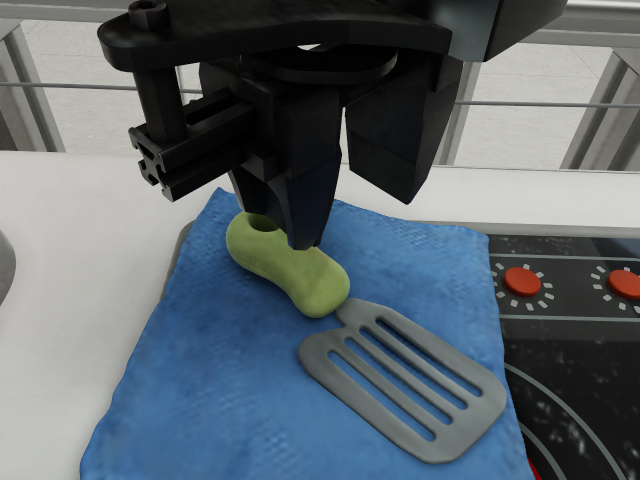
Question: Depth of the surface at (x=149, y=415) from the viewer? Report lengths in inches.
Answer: 4.8

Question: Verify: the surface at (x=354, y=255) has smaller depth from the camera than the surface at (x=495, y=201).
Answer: Yes

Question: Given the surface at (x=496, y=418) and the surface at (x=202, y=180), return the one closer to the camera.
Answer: surface at (x=202, y=180)

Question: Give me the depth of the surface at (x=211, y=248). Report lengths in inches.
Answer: 6.5

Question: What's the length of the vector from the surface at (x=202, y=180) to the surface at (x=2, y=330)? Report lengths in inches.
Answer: 4.2

